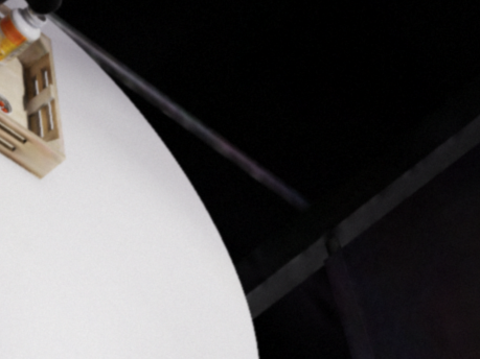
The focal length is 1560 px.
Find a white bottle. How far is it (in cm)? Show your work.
Pixel: (16, 31)
Endpoints: (1, 18), (26, 47)
Span in the image = √((26 - 1)² + (47 - 18)²) = 38 px
True span ≈ 5.5 cm
Distance from the camera = focal length · true span / span in the image = 1560 · 5.5 / 38 = 225.8 cm
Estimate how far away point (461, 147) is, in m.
3.375
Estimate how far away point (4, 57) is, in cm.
228.3
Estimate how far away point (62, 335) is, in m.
1.980
